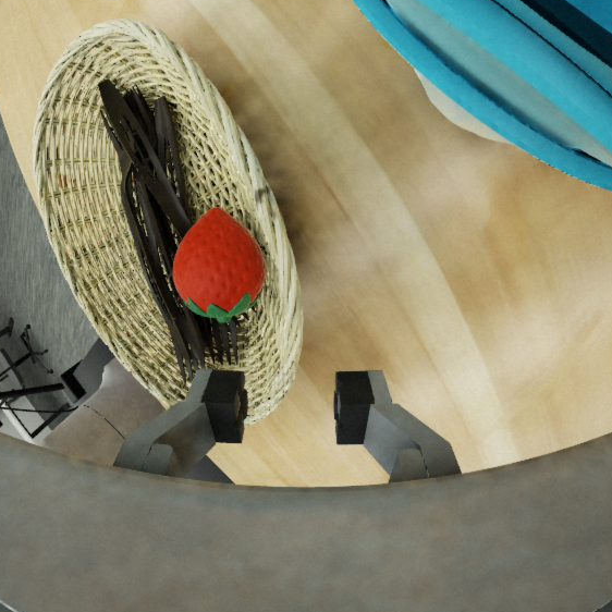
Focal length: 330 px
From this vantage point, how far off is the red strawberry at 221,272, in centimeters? 13.5 cm
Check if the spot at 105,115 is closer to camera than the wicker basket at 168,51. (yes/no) no
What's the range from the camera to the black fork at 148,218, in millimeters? 163 mm
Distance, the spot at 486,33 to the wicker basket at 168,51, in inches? 5.0 in
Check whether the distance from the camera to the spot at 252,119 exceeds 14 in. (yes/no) no
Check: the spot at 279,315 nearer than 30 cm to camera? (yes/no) yes
